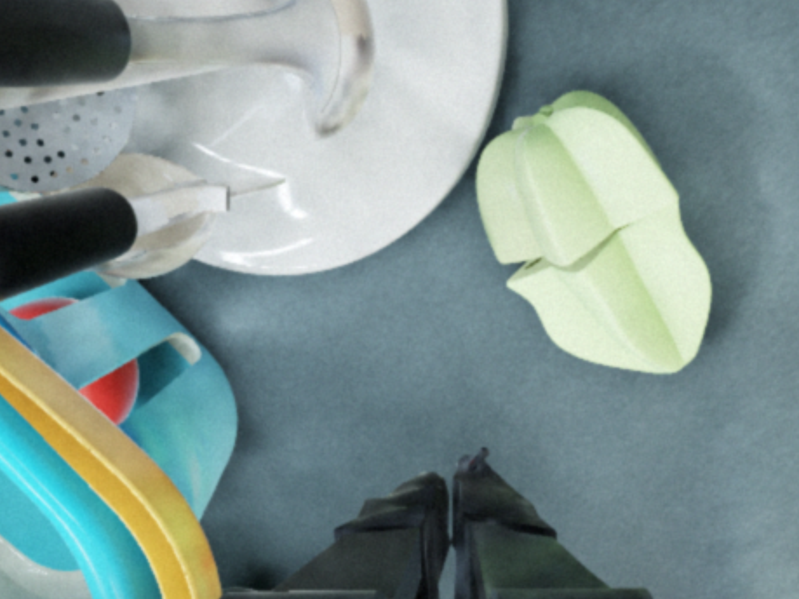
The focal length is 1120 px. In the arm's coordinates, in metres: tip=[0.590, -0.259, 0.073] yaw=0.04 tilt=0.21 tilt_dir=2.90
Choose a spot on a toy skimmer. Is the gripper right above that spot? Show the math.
Toy skimmer: at (54, 141)
Going straight down, the gripper lands at: (552, 313)
Gap right in the picture ≈ -0.118 m
Gap up in the picture ≈ 0.052 m
Picture right, in the arm's axes = (cos(yaw), sin(yaw)) = (cos(0.04), sin(0.04)) = (0.999, 0.040)
Picture up, in the arm's axes = (-sin(yaw), cos(yaw)) = (-0.040, 0.999)
Move = gap right × picture right + gap up × picture up = -0.118 × (0.999, 0.040) + 0.052 × (-0.040, 0.999) = (-0.120, 0.047) m
Target = tip + move = (0.590, -0.259) + (-0.120, 0.047) = (0.470, -0.212) m
Distance to move = √((-0.120)² + 0.047²) = 0.129 m
Lined up (within 0.02 m)? 0.129 ≥ 0.02, so no
